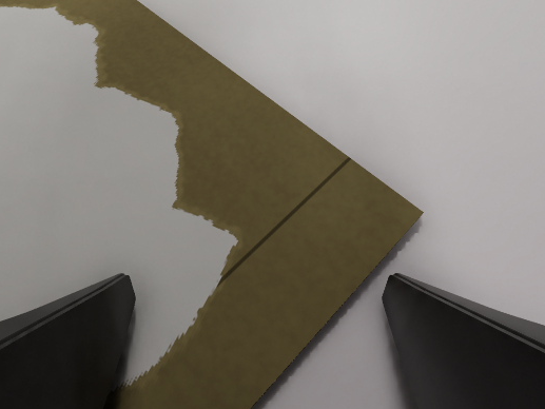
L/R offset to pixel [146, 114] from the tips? 4.3 cm left
